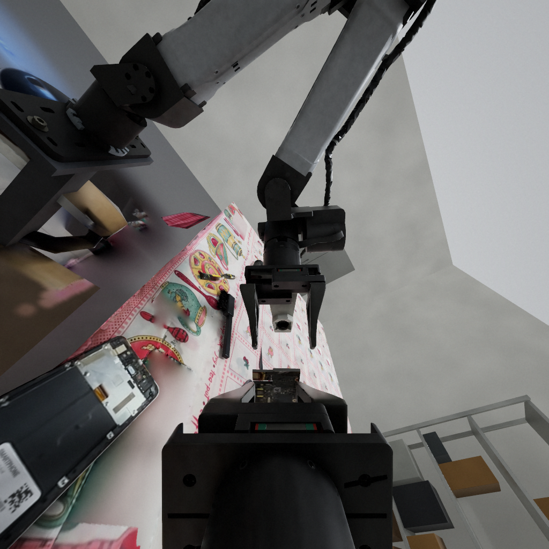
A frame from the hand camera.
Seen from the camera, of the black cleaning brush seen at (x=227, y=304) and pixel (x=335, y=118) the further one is the black cleaning brush seen at (x=227, y=304).
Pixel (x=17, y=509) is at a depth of 117 mm.
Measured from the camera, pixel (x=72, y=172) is 249 mm away.
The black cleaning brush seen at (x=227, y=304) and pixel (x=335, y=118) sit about 326 mm from each other.
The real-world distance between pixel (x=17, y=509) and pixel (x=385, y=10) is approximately 476 mm.
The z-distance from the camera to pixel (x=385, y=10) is 208 mm.
